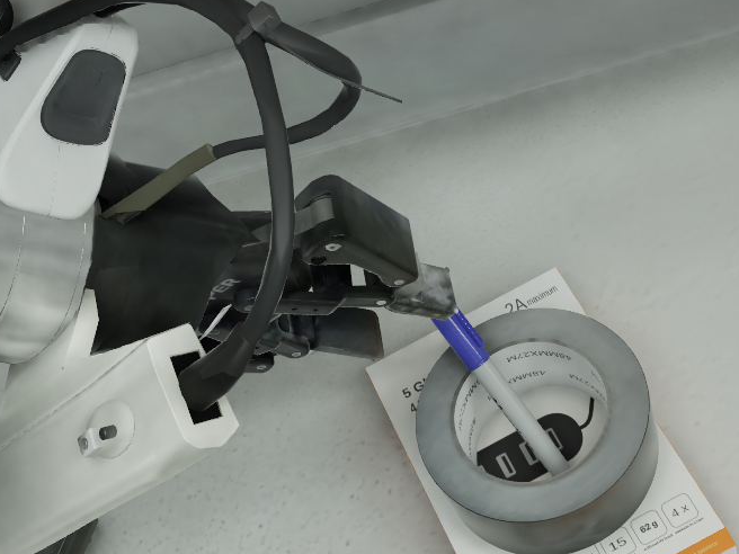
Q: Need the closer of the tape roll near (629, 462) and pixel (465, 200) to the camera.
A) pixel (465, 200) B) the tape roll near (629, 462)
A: B
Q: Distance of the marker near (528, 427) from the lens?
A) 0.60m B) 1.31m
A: A
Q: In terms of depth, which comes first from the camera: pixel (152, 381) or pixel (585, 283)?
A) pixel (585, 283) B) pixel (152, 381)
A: B
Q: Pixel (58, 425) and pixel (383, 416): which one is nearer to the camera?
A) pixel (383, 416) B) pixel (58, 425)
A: B
